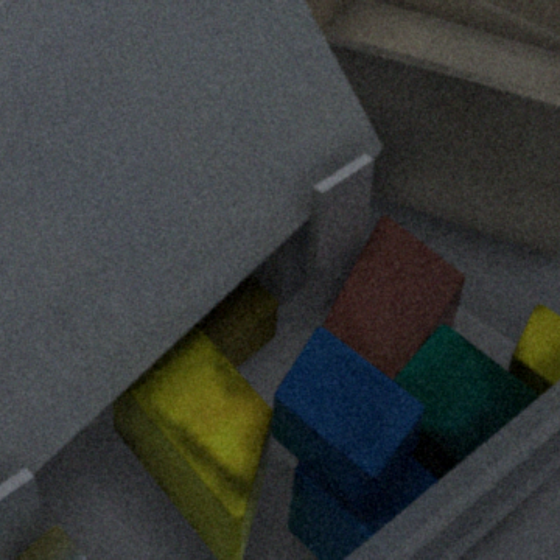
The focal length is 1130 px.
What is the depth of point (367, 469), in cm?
28.4
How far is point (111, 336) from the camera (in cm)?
32.2
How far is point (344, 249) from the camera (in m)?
0.37
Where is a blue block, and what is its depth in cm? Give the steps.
Position in the image: (333, 399)
Opposite edges: (286, 376), (402, 467)
Size in pixels = √((402 − 286)² + (467 − 376)²) = 147 px
Actual size ≈ 3.8 cm
Distance from the camera = focal length × actual size ÷ size in pixels = 1130 × 3.8 ÷ 147 = 29.2 cm
